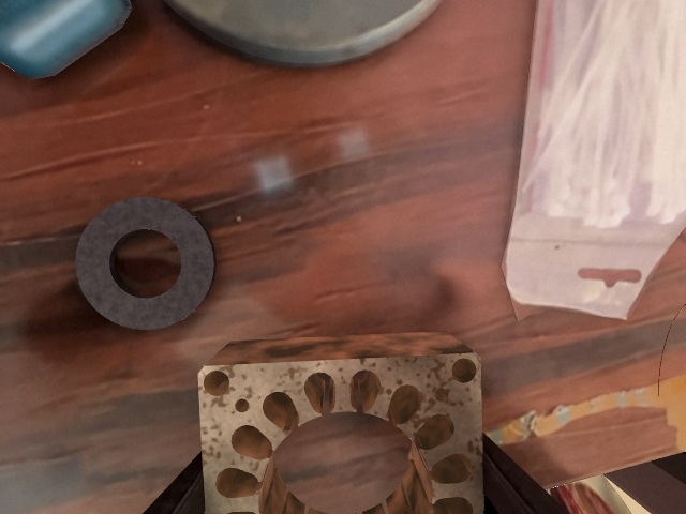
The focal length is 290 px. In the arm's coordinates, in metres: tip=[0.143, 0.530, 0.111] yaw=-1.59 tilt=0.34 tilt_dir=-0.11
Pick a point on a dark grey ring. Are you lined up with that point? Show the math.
Dark grey ring: at (178, 307)
Spot straight below the gripper: (339, 395)
Offset right in the picture ≈ -0.062 m
Offset up in the picture ≈ 0.041 m
Picture right, in the arm's axes = (cos(yaw), sin(yaw)) = (cos(-1.59), sin(-1.59)) = (-0.019, -1.000)
Picture up, in the arm's axes = (-sin(yaw), cos(yaw)) = (1.000, -0.019)
Move = offset right × picture right + offset up × picture up = -0.062 × (-0.019, -1.000) + 0.041 × (1.000, -0.019) = (0.042, 0.061) m
Target = tip + move = (0.143, 0.530) + (0.042, 0.061) = (0.185, 0.591) m
Distance to move = √(0.042² + 0.061²) = 0.074 m
Lined up (within 0.02 m)? 0.074 ≥ 0.02, so no
